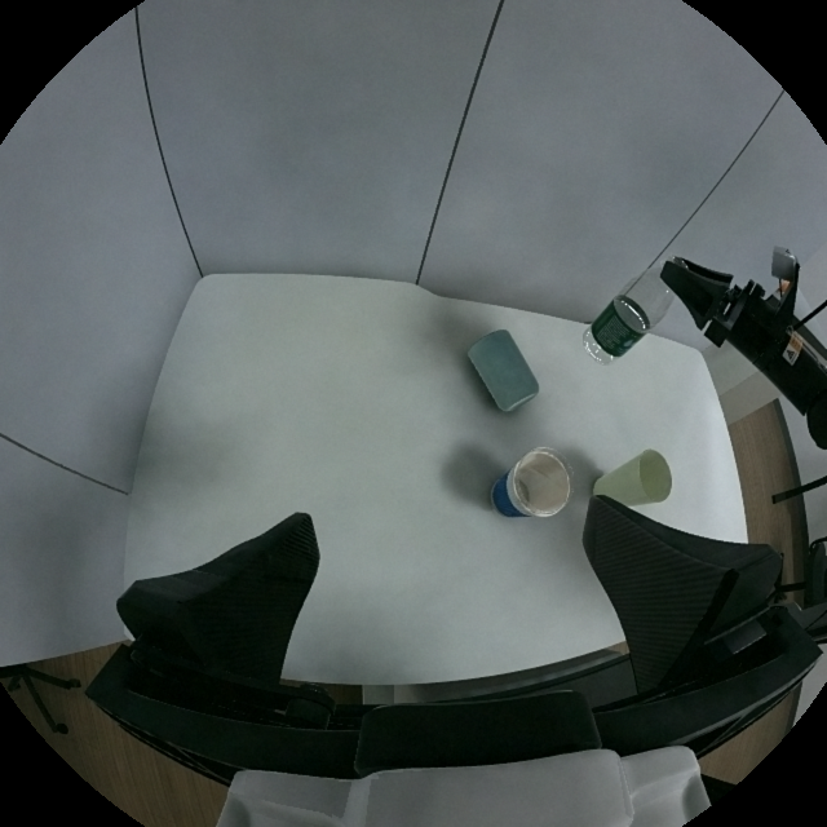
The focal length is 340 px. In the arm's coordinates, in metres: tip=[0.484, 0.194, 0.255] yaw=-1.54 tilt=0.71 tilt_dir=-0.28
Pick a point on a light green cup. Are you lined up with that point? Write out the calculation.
Light green cup: at (624, 481)
Where the gripper would land if lowered straight down: (383, 547)
Offset right in the picture ≈ 0.312 m
Offset up in the picture ≈ 0.057 m
Picture right, in the arm's axes = (cos(yaw), sin(yaw)) = (cos(-1.54), sin(-1.54)) = (0.031, -1.000)
Picture up, in the arm's axes = (-sin(yaw), cos(yaw)) = (1.000, 0.031)
Move = offset right * picture right + offset up * picture up = 0.312 * (0.031, -1.000) + 0.057 * (1.000, 0.031) = (0.067, -0.310) m
Goal = tip + move = (0.484, 0.194) + (0.067, -0.310) = (0.551, -0.116) m
Length of the move = sqrt(0.067^2 + (-0.310)^2) = 0.317 m
Lined up (within 0.02 m)? 0.317 >= 0.02, so no
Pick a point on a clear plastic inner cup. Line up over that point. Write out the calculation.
Clear plastic inner cup: at (551, 481)
Where the gripper would land if lowered straight down: (383, 547)
Offset right in the picture ≈ 0.202 m
Offset up in the picture ≈ 0.069 m
Picture right, in the arm's axes = (cos(yaw), sin(yaw)) = (cos(-1.54), sin(-1.54)) = (0.031, -1.000)
Picture up, in the arm's axes = (-sin(yaw), cos(yaw)) = (1.000, 0.031)
Move = offset right * picture right + offset up * picture up = 0.202 * (0.031, -1.000) + 0.069 * (1.000, 0.031) = (0.075, -0.200) m
Goal = tip + move = (0.484, 0.194) + (0.075, -0.200) = (0.559, -0.006) m
Length of the move = sqrt(0.075^2 + (-0.200)^2) = 0.214 m
Lined up to begin with (within 0.02 m)? 0.214 >= 0.02, so no
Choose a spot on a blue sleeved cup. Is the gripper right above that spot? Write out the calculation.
Blue sleeved cup: at (507, 490)
Where the gripper would land if lowered straight down: (383, 547)
Offset right in the picture ≈ 0.137 m
Offset up in the picture ≈ 0.059 m
Picture right, in the arm's axes = (cos(yaw), sin(yaw)) = (cos(-1.54), sin(-1.54)) = (0.031, -1.000)
Picture up, in the arm's axes = (-sin(yaw), cos(yaw)) = (1.000, 0.031)
Move = offset right * picture right + offset up * picture up = 0.137 * (0.031, -1.000) + 0.059 * (1.000, 0.031) = (0.063, -0.135) m
Goal = tip + move = (0.484, 0.194) + (0.063, -0.135) = (0.547, 0.059) m
Length of the move = sqrt(0.063^2 + (-0.135)^2) = 0.149 m
Lined up (within 0.02 m)? 0.149 >= 0.02, so no
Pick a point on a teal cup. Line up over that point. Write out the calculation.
Teal cup: at (503, 379)
Where the gripper would land if lowered straight down: (383, 547)
Offset right in the picture ≈ 0.157 m
Offset up in the picture ≈ 0.211 m
Picture right, in the arm's axes = (cos(yaw), sin(yaw)) = (cos(-1.54), sin(-1.54)) = (0.031, -1.000)
Picture up, in the arm's axes = (-sin(yaw), cos(yaw)) = (1.000, 0.031)
Move = offset right * picture right + offset up * picture up = 0.157 * (0.031, -1.000) + 0.211 * (1.000, 0.031) = (0.216, -0.150) m
Goal = tip + move = (0.484, 0.194) + (0.216, -0.150) = (0.700, 0.044) m
Length of the move = sqrt(0.216^2 + (-0.150)^2) = 0.263 m
Lined up to begin with (within 0.02 m)? 0.263 >= 0.02, so no
